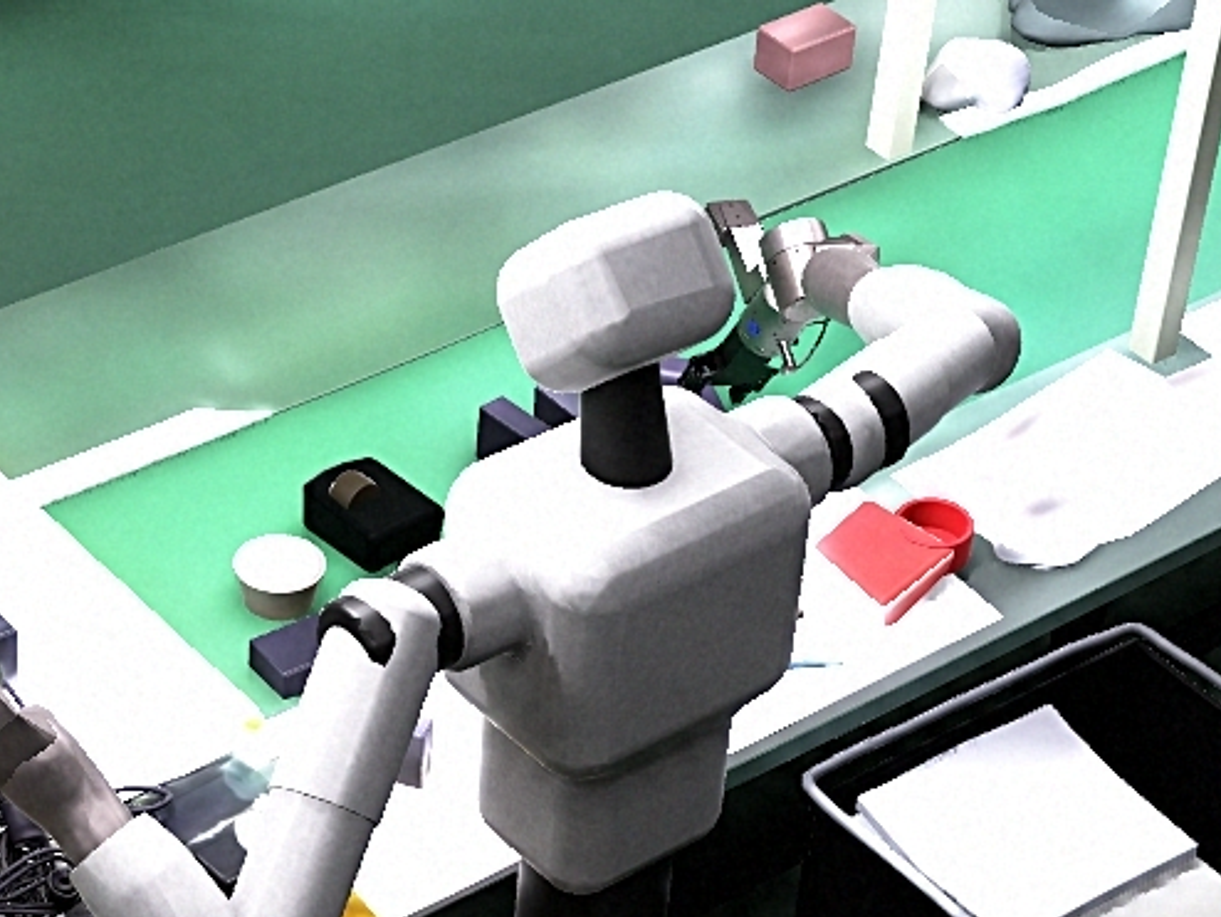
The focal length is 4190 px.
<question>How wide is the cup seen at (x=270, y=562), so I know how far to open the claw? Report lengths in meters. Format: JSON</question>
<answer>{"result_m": 0.08}</answer>
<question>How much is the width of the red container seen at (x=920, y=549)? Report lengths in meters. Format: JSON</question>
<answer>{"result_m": 0.11}</answer>
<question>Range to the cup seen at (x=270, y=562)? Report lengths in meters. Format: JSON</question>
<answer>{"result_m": 3.93}</answer>
